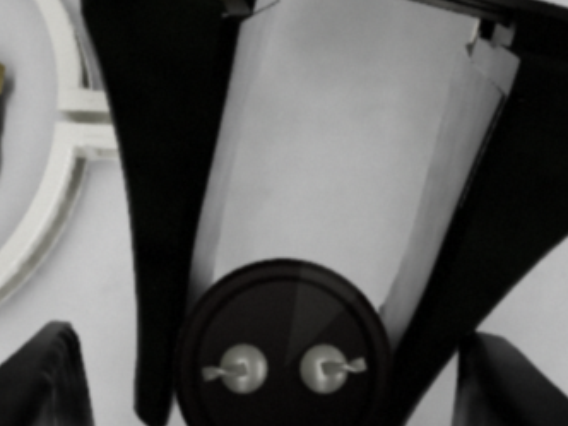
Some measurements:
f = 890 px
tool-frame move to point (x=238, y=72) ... Left by 0.006 m, up by 0.043 m, forward by 0.013 m
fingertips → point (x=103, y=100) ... 0.122 m
